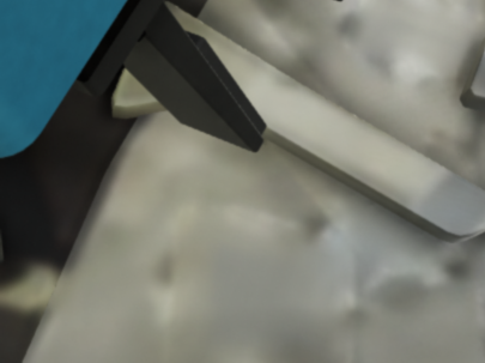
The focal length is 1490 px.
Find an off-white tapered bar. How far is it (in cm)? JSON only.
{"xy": [379, 171], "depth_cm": 39.9}
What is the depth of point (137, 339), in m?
0.389
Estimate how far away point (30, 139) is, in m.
0.264
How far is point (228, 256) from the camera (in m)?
0.398
